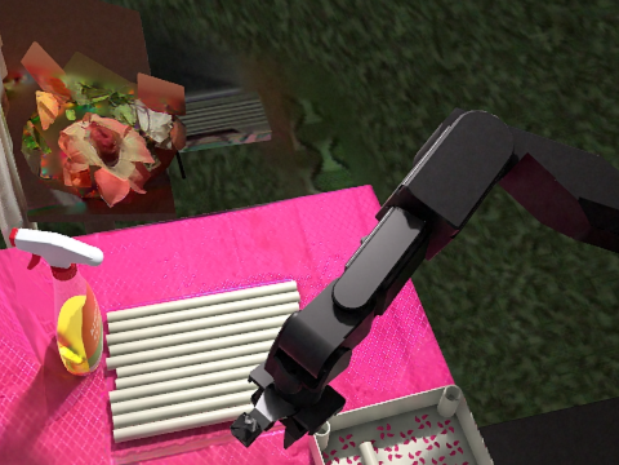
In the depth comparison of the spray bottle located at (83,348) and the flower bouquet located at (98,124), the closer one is the spray bottle.
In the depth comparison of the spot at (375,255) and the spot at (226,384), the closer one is the spot at (375,255).
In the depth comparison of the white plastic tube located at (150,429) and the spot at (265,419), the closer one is the spot at (265,419).
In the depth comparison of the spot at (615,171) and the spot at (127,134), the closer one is the spot at (615,171).
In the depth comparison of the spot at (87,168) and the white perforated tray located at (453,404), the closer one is the white perforated tray located at (453,404).
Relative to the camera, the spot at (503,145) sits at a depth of 1.11 meters.
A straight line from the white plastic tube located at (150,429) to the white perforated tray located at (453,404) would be 0.41 meters long.
